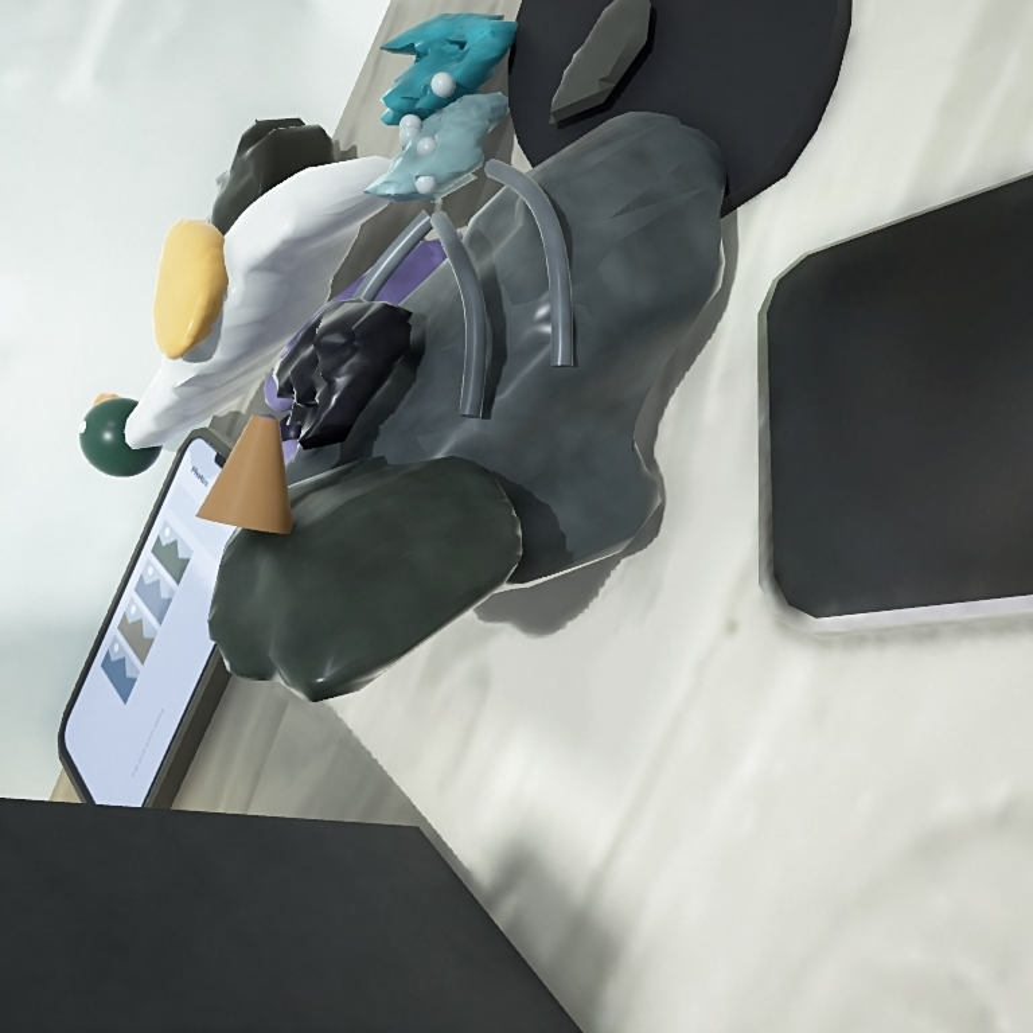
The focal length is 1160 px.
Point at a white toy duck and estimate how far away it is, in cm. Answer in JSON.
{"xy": [256, 297], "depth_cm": 33.1}
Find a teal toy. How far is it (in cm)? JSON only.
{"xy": [437, 109], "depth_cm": 33.3}
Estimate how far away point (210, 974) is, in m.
0.208
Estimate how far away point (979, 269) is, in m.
0.218
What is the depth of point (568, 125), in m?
0.320
